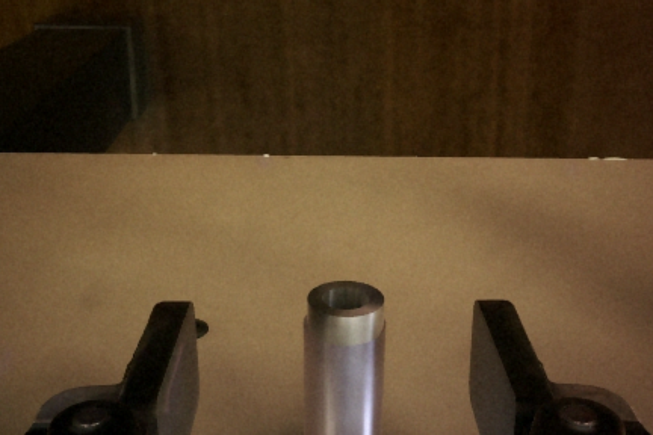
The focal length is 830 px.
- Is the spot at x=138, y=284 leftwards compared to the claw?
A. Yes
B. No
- A
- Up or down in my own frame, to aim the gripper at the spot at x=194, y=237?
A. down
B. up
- A
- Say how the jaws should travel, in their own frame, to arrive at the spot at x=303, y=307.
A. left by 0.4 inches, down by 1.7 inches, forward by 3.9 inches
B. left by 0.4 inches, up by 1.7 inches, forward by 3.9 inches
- A
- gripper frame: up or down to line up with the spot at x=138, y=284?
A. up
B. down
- B
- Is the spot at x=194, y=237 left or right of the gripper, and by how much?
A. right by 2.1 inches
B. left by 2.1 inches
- B
